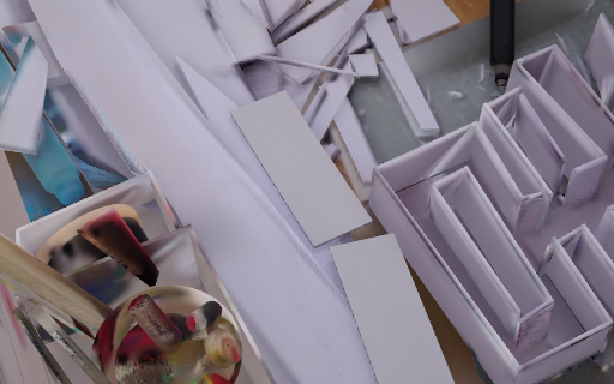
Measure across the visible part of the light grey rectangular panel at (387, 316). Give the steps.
True span: about 5.2 cm
Edge pixels: (357, 327), (423, 304)
Span in pixels = sqrt((423 - 357)^2 + (327 - 304)^2) = 70 px
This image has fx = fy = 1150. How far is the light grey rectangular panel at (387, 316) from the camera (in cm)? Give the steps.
Depth = focal length * true span / span in pixels = 1150 * 5.2 / 70 = 85.4 cm
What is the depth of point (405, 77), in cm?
98.9
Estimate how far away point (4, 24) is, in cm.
102.7
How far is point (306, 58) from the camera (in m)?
1.00
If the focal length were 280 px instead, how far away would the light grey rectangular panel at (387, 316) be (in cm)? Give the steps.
Depth = focal length * true span / span in pixels = 280 * 5.2 / 70 = 20.8 cm
